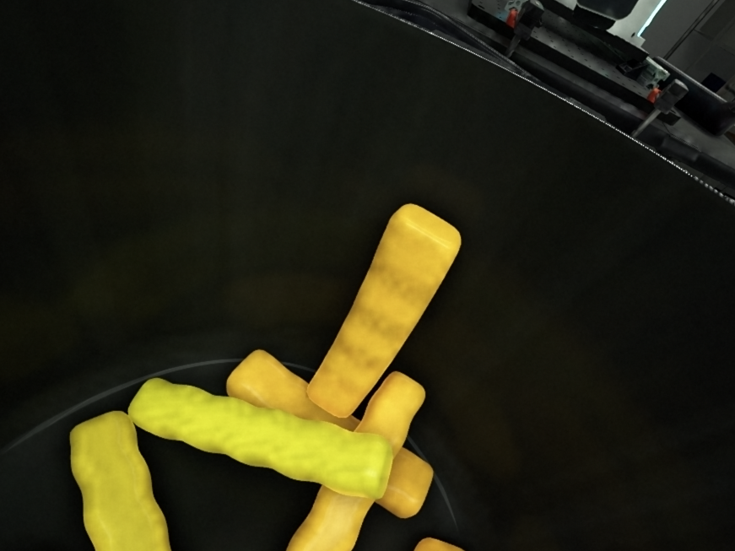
the toy chip seen at 114,473 depth (from camera)	6.6 centimetres
the spot at 513,413 depth from viewpoint	7.3 centimetres
nearer to lens (the spot at 530,511 / the spot at 709,105)	the spot at 530,511
the spot at 724,89 vs the spot at 631,163 depth delta	51.0 centimetres
the spot at 89,381 depth	8.0 centimetres
estimated 3D distance, the spot at 513,413 to the spot at 631,163	5.0 centimetres
lens-to-spot at 135,226 distance	6.4 centimetres
